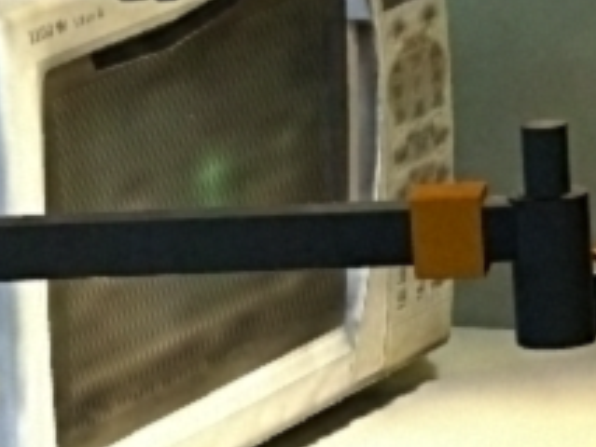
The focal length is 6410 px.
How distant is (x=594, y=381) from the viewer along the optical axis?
12.010ft

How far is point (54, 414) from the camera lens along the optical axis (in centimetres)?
323.6

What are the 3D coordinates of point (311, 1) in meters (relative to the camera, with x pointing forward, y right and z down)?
(3.485, 0.008, -0.121)

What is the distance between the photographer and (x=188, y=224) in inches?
86.64

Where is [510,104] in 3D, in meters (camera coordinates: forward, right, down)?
(3.764, 0.125, -0.070)

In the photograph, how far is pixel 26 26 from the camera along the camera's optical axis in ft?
10.480

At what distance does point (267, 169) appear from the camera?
135.42 inches

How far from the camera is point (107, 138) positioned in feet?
10.737

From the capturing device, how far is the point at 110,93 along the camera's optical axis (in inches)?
128.96

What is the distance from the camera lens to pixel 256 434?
3451 millimetres

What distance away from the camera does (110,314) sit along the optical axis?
328.3 cm
